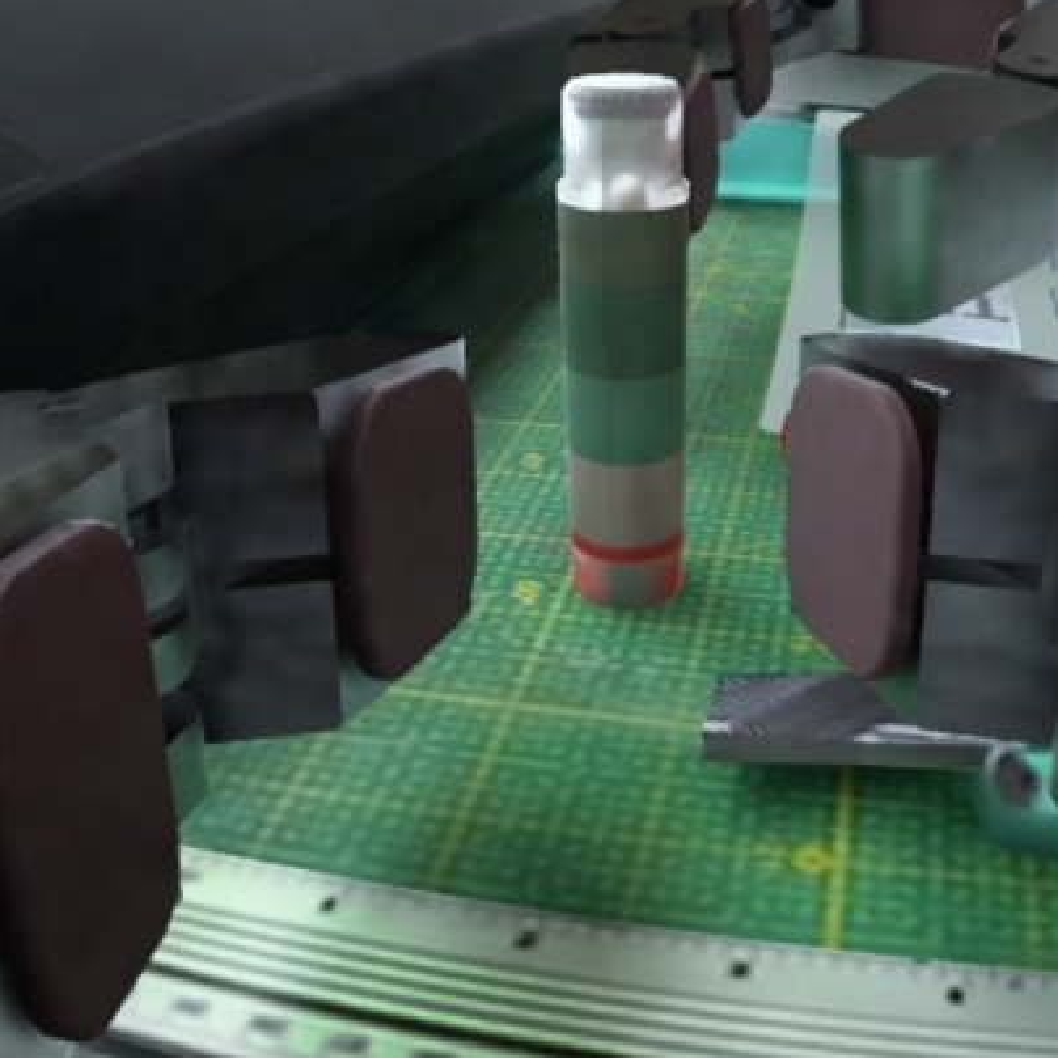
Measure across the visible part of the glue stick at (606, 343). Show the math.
Real size ≈ 1.9 cm
Edge pixels: (563, 343), (685, 343)
Size in the image = 685 - 563 = 122 px
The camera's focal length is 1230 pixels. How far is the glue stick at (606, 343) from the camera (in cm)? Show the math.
Distance = focal length × real size / size in the image = 1230 × 1.9 / 122 = 19.2 cm
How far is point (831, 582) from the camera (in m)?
0.13
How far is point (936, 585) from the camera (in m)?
0.11
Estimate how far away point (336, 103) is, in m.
0.23
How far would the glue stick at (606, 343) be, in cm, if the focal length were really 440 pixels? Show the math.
Distance = focal length × real size / size in the image = 440 × 1.9 / 122 = 6.9 cm
